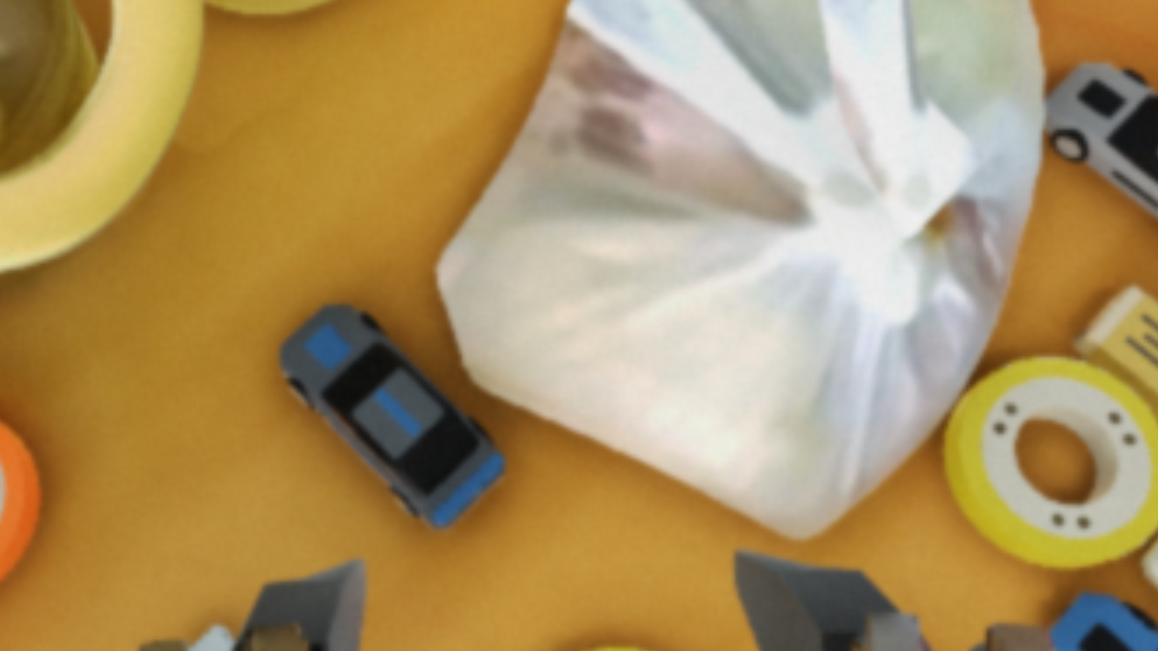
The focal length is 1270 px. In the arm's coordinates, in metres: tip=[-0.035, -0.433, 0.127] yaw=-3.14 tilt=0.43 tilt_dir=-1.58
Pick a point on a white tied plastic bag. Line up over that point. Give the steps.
White tied plastic bag: at (816, 197)
Where the gripper would land: (528, 620)
Gap right in the picture ≈ 0.069 m
Gap up in the picture ≈ 0.088 m
Picture right, in the arm's axes = (cos(yaw), sin(yaw)) = (cos(-3.14), sin(-3.14)) = (-1.000, -0.002)
Picture up, in the arm's axes = (-sin(yaw), cos(yaw)) = (0.002, -1.000)
Move = gap right × picture right + gap up × picture up = 0.069 × (-1.000, -0.002) + 0.088 × (0.002, -1.000) = (-0.069, -0.088) m
Goal = tip + move = (-0.035, -0.433) + (-0.069, -0.088) = (-0.104, -0.521) m
Length of the move = √((-0.069)² + (-0.088)²) = 0.112 m
Lined up to begin with (within 0.02 m)? 0.112 ≥ 0.02, so no
